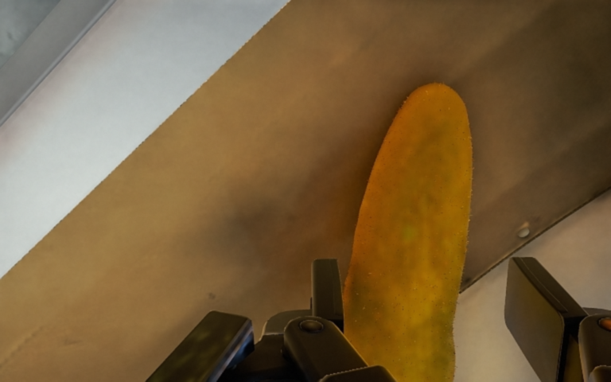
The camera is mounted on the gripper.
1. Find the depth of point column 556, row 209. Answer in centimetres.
19.7cm
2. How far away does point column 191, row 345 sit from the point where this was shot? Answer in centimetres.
10.6cm
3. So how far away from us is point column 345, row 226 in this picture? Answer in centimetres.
17.3cm
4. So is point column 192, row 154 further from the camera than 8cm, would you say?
yes
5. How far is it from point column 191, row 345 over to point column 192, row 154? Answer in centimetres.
5.4cm
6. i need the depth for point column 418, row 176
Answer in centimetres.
14.0cm
